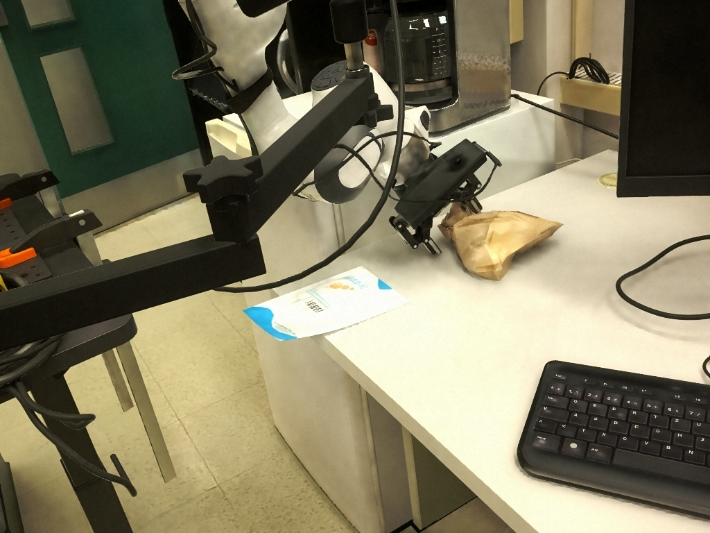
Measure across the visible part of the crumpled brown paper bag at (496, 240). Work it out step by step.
True span ≈ 10.8 cm
Edges: (489, 280), (502, 211)
Span in the image = √((502 − 489)² + (280 − 211)²) = 70 px
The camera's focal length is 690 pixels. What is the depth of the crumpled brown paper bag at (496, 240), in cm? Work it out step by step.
Depth = focal length × true span / span in the image = 690 × 10.8 / 70 = 106.5 cm
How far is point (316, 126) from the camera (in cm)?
47.6
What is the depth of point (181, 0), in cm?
72.7
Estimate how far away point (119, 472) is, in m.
0.677
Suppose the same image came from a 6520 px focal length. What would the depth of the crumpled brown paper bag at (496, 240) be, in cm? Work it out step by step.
Depth = focal length × true span / span in the image = 6520 × 10.8 / 70 = 1005.9 cm
